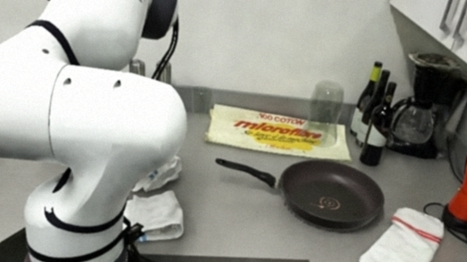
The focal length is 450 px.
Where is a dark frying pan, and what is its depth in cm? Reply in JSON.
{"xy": [331, 189], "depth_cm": 142.6}
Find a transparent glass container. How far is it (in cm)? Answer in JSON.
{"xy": [314, 132], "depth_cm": 162.9}
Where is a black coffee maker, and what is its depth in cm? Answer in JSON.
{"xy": [452, 90], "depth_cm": 161.7}
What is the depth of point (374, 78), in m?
1.67
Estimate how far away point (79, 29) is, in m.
0.52
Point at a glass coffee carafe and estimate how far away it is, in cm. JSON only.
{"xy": [419, 126], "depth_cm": 167.5}
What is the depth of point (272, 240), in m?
1.18
